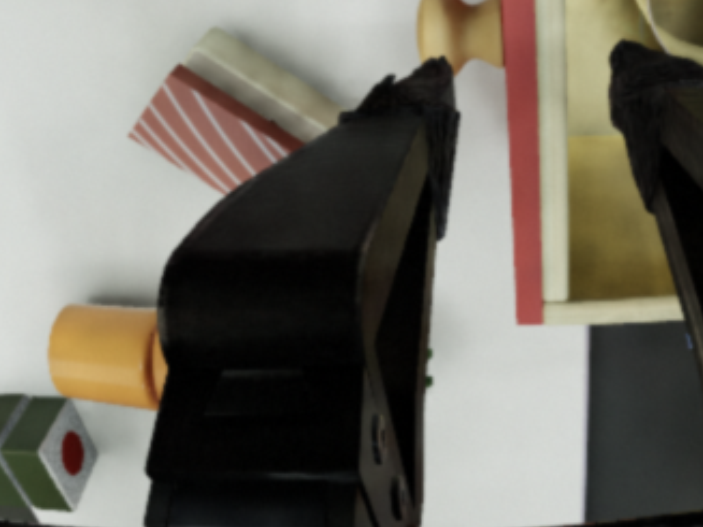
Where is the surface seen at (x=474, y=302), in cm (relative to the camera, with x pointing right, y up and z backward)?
(4.4, -1.4, -29.9)

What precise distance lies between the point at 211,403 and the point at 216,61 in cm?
17.7

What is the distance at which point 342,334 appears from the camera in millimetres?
76

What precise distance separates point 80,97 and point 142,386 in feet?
0.332

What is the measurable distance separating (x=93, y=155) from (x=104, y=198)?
1.7 centimetres

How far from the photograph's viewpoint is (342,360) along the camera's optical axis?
3.04 inches

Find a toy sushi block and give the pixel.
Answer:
(276, 104)

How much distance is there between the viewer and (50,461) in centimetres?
33.0

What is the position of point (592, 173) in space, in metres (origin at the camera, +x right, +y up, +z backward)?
(0.069, 0.025, -0.232)

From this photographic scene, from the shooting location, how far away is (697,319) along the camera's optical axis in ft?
0.357

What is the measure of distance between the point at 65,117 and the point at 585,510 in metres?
0.277

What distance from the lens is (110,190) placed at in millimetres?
292

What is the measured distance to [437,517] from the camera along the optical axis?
36.8 cm

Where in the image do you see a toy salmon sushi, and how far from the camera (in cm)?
(177, 117), 23.6 cm

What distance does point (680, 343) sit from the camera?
0.306m

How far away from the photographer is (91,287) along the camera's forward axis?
318 mm
